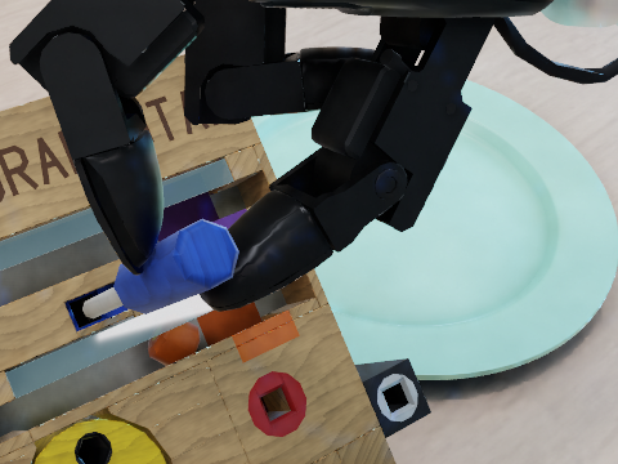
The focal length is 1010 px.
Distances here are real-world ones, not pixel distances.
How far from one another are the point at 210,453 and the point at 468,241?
25.4 cm

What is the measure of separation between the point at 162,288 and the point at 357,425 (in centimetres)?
14.7

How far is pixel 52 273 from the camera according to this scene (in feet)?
1.146

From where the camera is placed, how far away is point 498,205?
0.576 metres

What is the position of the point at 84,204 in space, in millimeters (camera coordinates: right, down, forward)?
(-74, -9, 333)

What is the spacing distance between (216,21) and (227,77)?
0.015 meters

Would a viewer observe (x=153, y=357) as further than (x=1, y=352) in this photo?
Yes

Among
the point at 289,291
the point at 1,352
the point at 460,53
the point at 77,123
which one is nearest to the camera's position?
the point at 77,123

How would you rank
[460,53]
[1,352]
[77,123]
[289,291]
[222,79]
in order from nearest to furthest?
[77,123] < [460,53] < [222,79] < [1,352] < [289,291]

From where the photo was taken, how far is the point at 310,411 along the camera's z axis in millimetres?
357

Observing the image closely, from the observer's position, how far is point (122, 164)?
0.227 m

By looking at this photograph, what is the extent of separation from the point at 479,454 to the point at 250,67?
0.835ft

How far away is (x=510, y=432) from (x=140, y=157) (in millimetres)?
299

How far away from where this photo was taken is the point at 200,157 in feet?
1.164

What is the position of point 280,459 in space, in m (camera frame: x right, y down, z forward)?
(-0.010, 0.078, 0.348)

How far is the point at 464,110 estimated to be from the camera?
0.254m

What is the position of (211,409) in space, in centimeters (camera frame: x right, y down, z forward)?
(-3.3, 6.0, 34.0)

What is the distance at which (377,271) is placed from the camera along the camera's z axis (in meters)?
0.529

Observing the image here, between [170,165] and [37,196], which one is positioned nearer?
[37,196]

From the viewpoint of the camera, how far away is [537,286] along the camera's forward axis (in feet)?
1.721

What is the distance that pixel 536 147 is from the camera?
60.5 cm

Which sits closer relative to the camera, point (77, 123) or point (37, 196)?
point (77, 123)
